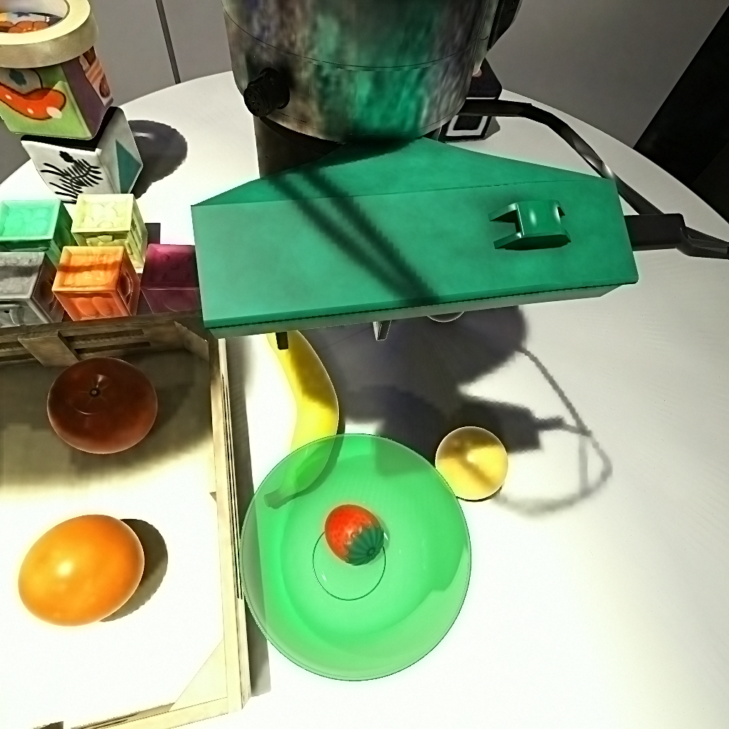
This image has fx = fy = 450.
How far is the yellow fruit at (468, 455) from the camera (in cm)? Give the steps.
Physical size ≈ 5.9 cm
Edge pixels: (451, 432), (495, 491)
Apparent size = √((495 - 451)² + (491 - 432)²) = 74 px
Distance from the camera = focal length × physical size / apparent size = 450 × 5.9 / 74 = 35.9 cm
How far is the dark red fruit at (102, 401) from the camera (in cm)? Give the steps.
Physical size ≈ 7.3 cm
Edge pixels: (102, 356), (102, 453)
Apparent size = 453 - 356 = 97 px
Distance from the camera = focal length × physical size / apparent size = 450 × 7.3 / 97 = 33.9 cm
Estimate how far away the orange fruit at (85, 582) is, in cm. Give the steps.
Physical size ≈ 6.7 cm
Edge pixels: (57, 524), (103, 617)
Apparent size = √((103 - 57)² + (617 - 524)²) = 104 px
Distance from the camera = focal length × physical size / apparent size = 450 × 6.7 / 104 = 29.0 cm
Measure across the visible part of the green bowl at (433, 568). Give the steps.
Physical size ≈ 15.1 cm
Edge pixels: (239, 557), (471, 557)
Apparent size = 471 - 239 = 232 px
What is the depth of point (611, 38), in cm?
81.3
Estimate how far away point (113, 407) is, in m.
0.33
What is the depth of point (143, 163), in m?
0.57
